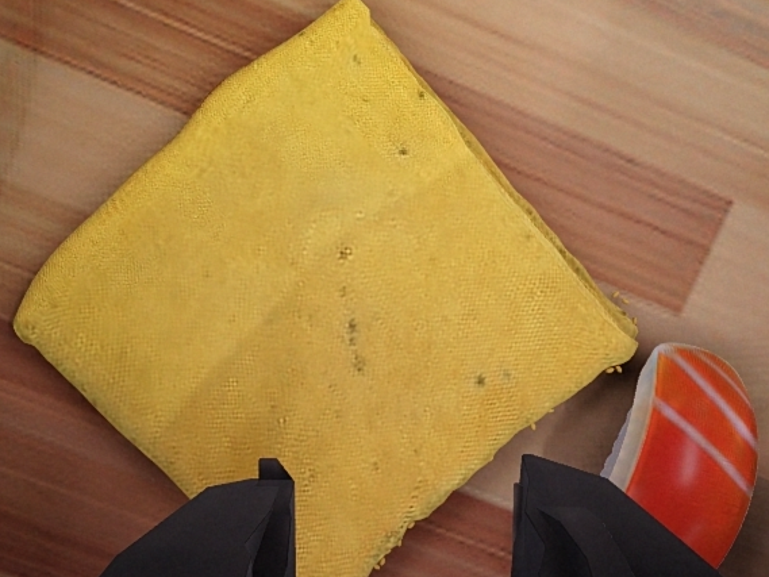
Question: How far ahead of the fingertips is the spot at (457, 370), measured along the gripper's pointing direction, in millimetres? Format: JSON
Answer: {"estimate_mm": 86}

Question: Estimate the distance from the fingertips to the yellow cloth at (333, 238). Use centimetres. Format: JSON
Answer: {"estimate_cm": 8.9}

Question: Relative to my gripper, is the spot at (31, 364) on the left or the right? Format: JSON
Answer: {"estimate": "left"}

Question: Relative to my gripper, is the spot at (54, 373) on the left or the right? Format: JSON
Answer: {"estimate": "left"}

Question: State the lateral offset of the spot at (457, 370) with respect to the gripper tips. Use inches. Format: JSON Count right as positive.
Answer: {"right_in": 0.6}

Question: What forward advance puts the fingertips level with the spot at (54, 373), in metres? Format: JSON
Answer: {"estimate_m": 0.092}

